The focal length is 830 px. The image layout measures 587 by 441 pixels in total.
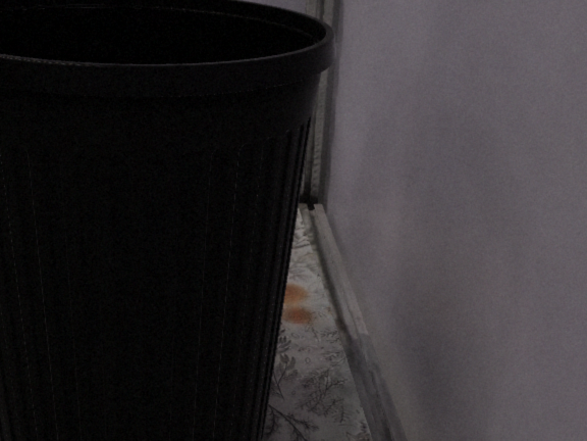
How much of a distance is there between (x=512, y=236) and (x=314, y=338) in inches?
10.38

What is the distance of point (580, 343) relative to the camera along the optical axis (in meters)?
0.391

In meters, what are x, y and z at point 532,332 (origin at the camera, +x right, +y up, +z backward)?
(0.126, -0.059, -0.443)

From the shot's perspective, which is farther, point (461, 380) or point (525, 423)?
point (461, 380)

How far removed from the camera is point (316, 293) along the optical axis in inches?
30.31

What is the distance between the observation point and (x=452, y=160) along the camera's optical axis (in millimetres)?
573

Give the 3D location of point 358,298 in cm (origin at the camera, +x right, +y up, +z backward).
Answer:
(6.7, -8.1, -86.5)

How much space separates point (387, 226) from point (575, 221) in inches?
13.92

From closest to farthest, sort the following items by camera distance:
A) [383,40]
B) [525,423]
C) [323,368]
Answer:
[525,423]
[323,368]
[383,40]

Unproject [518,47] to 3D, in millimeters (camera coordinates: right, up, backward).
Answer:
(124, 96, -465)

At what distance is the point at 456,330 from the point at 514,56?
0.189m

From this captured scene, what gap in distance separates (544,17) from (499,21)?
6.2 cm

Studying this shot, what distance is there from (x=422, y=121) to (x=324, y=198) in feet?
1.414

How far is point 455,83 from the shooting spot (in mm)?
570

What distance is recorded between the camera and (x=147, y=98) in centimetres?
37.8

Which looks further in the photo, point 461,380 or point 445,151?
point 445,151

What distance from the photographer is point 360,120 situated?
2.838 feet

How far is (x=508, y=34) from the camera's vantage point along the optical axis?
48.0 cm

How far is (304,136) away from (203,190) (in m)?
0.081

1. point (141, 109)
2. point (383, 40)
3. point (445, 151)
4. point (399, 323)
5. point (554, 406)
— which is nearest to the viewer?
point (141, 109)

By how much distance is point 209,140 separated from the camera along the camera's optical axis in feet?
1.315

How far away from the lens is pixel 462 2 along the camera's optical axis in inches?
21.96

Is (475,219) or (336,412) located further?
(336,412)
